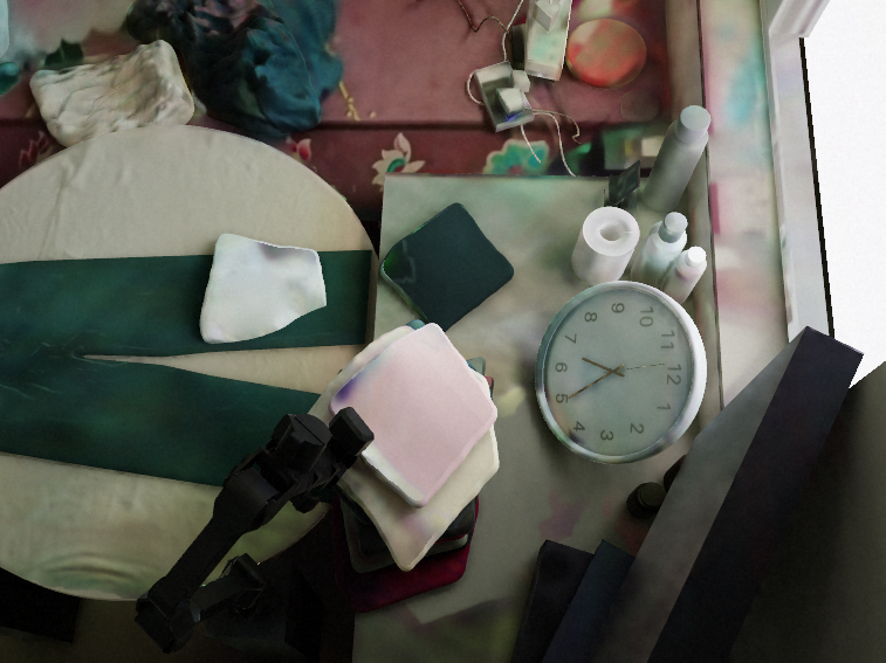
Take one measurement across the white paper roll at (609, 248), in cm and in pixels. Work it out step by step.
Actual size ≈ 9.8 cm
Opposite edges: (578, 236), (630, 256)
Apparent size = √((630 − 578)² + (256 − 236)²) = 56 px
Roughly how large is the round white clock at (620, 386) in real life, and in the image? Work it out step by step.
Actual size ≈ 30.7 cm
Opposite edges: (620, 280), (620, 463)
Apparent size = 463 − 280 = 183 px
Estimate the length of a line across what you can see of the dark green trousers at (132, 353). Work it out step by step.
Actual size ≈ 44.2 cm
Opposite edges: (129, 257), (136, 473)
Apparent size = √((136 − 129)² + (473 − 257)²) = 216 px
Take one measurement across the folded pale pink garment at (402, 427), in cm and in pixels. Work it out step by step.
Actual size ≈ 22.3 cm
Opposite edges: (362, 462), (470, 370)
Apparent size = √((470 − 362)² + (462 − 370)²) = 142 px
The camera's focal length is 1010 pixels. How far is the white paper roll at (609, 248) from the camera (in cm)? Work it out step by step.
Depth = focal length × actual size / apparent size = 1010 × 9.8 / 56 = 176.8 cm
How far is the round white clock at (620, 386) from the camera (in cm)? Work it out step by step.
Depth = focal length × actual size / apparent size = 1010 × 30.7 / 183 = 169.4 cm
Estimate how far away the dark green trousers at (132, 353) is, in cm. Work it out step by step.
Depth = focal length × actual size / apparent size = 1010 × 44.2 / 216 = 206.7 cm
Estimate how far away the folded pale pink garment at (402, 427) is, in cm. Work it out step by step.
Depth = focal length × actual size / apparent size = 1010 × 22.3 / 142 = 158.6 cm
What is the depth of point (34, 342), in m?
1.979
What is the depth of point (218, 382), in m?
1.921
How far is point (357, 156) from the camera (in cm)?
215.0
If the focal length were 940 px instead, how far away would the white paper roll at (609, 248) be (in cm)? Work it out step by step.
Depth = focal length × actual size / apparent size = 940 × 9.8 / 56 = 164.5 cm
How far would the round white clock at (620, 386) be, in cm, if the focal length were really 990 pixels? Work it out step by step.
Depth = focal length × actual size / apparent size = 990 × 30.7 / 183 = 166.1 cm
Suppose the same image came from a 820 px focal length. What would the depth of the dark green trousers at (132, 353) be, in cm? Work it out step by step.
Depth = focal length × actual size / apparent size = 820 × 44.2 / 216 = 167.8 cm
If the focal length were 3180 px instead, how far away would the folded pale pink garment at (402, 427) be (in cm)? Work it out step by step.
Depth = focal length × actual size / apparent size = 3180 × 22.3 / 142 = 499.4 cm
